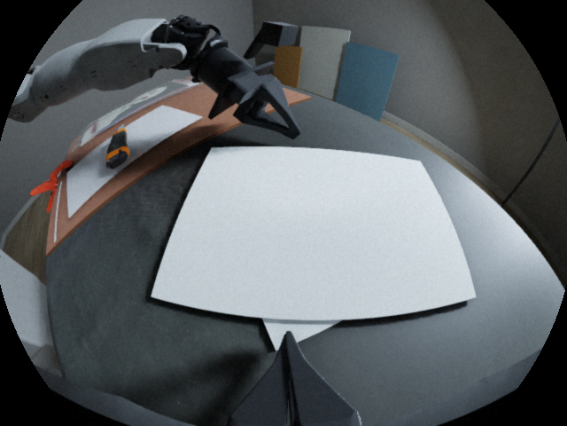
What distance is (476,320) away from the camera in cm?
11.2

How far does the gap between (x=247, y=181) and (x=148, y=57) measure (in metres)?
0.219

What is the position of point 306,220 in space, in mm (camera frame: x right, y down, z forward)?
(21, 7, 180)

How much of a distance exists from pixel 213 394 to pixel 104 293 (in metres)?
0.143

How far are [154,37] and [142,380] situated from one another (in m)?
0.430

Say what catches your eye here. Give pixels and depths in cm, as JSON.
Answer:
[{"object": "reddish-brown cutting mat", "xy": [221, 123], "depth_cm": 30.2}, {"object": "orange spring clamp", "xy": [66, 165], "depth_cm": 25.6}, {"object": "large white board", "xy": [299, 241], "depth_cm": 16.6}, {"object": "white sheet", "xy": [93, 177], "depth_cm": 23.3}]

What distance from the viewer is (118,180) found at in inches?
8.89

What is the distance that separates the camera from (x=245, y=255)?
0.521 feet

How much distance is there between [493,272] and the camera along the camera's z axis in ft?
0.454

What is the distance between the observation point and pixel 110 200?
20.8 centimetres

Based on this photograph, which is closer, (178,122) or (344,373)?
(344,373)

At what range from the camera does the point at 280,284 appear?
0.472 ft

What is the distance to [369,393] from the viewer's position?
9.4 cm

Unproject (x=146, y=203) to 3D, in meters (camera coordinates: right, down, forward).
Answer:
(-0.165, -0.011, 0.204)

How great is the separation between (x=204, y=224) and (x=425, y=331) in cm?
22.0

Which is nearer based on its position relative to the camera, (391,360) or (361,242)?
(391,360)

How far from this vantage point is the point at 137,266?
15.5cm

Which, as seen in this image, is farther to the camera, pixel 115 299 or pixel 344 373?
pixel 115 299
